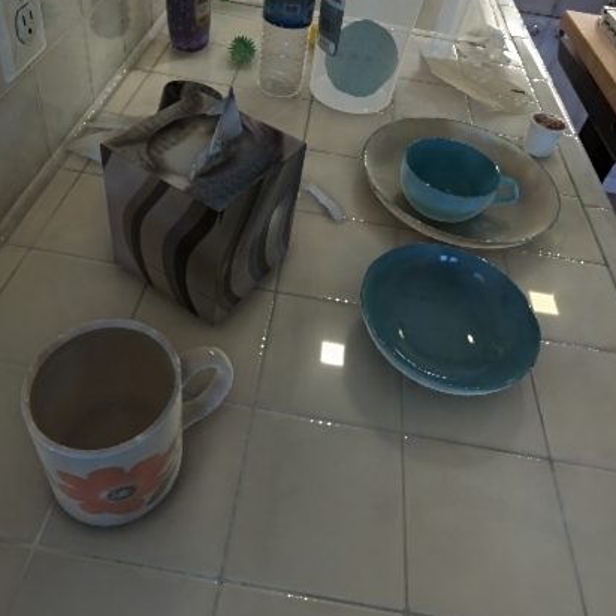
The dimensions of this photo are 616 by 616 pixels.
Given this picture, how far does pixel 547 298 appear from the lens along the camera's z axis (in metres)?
0.542

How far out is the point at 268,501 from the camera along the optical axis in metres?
0.390

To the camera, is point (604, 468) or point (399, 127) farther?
point (399, 127)

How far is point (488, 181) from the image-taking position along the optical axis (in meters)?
0.579

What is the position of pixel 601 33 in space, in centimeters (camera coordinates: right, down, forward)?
(59.7, -56.0, 104.6)

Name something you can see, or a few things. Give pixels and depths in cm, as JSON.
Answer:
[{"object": "striped tissue box", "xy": [238, 193], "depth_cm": 37.6}, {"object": "clear plastic pitcher", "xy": [367, 24], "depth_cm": 59.7}, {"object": "flowered mug", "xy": [81, 422], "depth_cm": 30.1}, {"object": "blue bowl", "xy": [435, 292], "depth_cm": 50.6}, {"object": "small blue cup", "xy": [450, 190], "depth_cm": 60.7}, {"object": "purple dish soap bottle", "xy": [184, 2], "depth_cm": 66.8}]

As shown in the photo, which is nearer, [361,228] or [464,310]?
[464,310]

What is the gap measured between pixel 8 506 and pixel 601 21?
4.119 ft

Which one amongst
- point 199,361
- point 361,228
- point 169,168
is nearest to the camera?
point 199,361

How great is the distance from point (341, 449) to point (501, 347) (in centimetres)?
16.1

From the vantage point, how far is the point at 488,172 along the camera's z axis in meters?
0.578

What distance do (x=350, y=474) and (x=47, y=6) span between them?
475 mm

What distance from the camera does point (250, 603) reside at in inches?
13.99

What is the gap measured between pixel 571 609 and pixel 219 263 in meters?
0.312

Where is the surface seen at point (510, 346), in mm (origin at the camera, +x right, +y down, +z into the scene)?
(166, 26, 469)

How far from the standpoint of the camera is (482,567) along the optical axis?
38.7 cm

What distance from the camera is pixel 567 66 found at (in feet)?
3.601

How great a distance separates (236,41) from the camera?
2.361 ft
